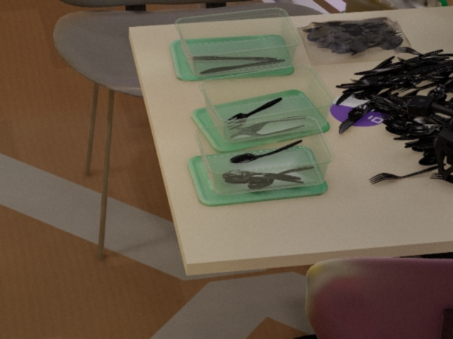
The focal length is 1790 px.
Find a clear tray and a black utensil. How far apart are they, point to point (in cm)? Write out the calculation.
Clear tray: pixel (220, 53), depth: about 349.8 cm
Black utensil: pixel (411, 72), depth: about 353.0 cm
Difference in the image plane: about 37.7 cm
Depth difference = 353.0 - 349.8 = 3.2 cm
Distance = sqrt(difference in the image plane^2 + depth difference^2) = sqrt(37.7^2 + 3.2^2) = 37.8 cm
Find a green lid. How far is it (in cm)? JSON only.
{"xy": [199, 177], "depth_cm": 326.1}
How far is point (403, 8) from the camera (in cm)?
412.8
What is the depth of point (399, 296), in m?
2.583
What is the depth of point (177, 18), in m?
4.314
